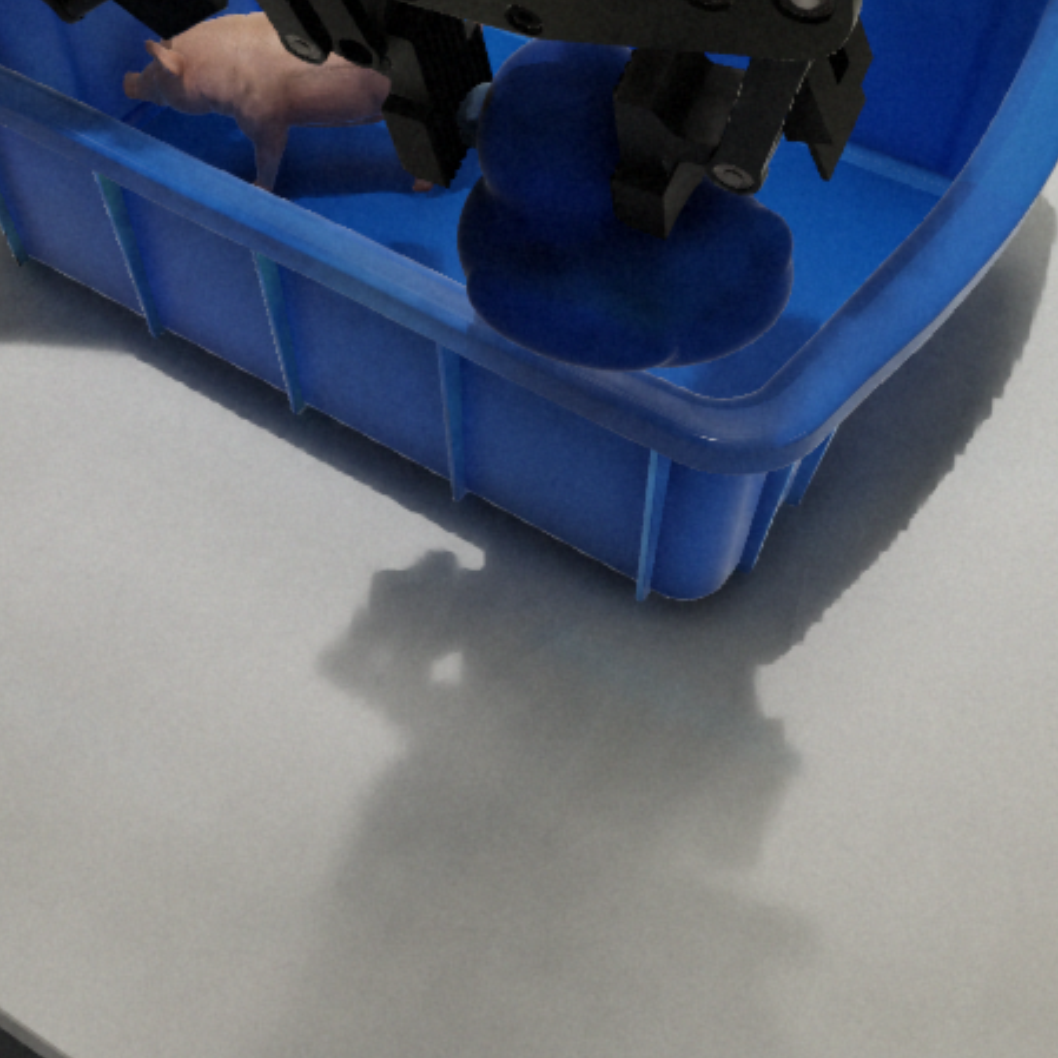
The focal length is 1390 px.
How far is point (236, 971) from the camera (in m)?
0.26
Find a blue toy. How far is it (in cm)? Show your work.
Location: (550, 121)
Endpoints: (471, 91), (714, 360)
Size in pixels = √((714 - 471)² + (360 - 91)²) = 363 px
True size ≈ 5.4 cm
Distance = focal length · true size / size in pixels = 1390 · 5.4 / 363 = 20.7 cm
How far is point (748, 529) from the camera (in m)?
0.30
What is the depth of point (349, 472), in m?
0.33
